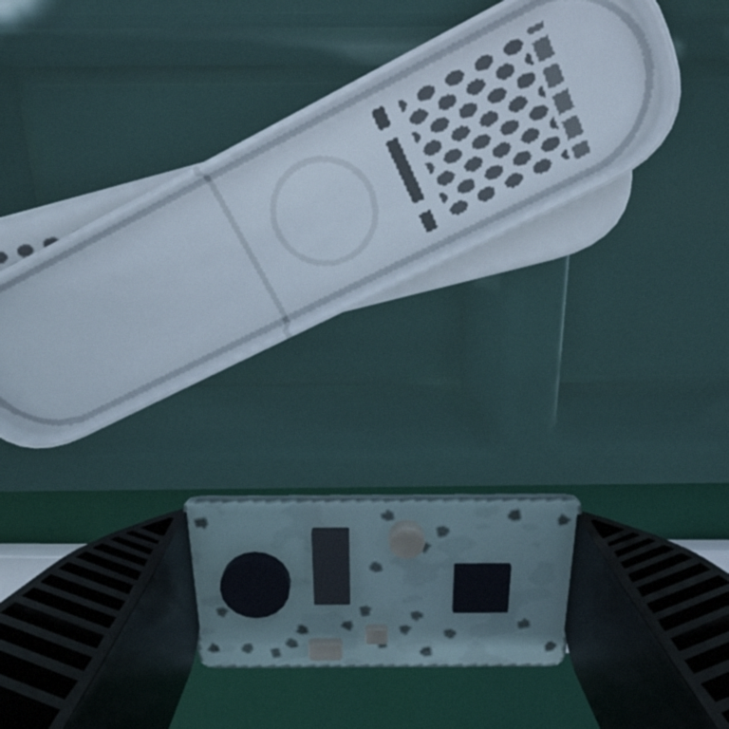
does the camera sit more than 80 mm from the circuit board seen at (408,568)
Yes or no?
Yes.
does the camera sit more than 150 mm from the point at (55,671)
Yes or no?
No.
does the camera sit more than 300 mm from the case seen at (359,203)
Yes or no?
No.
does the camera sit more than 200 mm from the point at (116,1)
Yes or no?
No.
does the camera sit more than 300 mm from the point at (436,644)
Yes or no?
No.
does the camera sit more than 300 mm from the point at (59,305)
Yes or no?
No.
